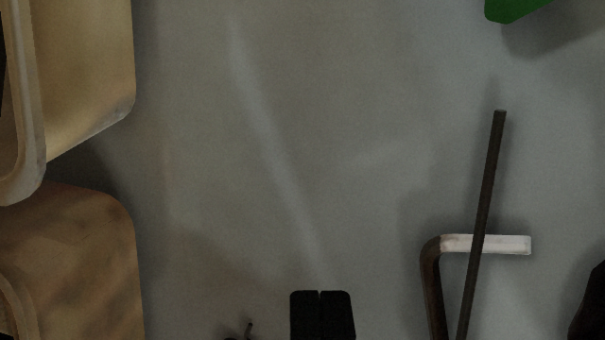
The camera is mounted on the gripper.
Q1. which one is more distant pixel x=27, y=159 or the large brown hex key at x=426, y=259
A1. large brown hex key at x=426, y=259

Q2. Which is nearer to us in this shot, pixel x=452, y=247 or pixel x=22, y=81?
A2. pixel x=22, y=81

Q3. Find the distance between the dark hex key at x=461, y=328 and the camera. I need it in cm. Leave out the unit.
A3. 27.3

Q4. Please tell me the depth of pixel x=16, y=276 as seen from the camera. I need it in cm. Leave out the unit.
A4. 24.3

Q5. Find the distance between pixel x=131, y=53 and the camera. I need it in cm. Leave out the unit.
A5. 29.0

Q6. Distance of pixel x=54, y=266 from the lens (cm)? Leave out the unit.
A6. 27.2

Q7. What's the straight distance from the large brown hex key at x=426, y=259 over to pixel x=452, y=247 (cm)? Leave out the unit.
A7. 1.3

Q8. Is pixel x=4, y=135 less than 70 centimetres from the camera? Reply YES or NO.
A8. YES

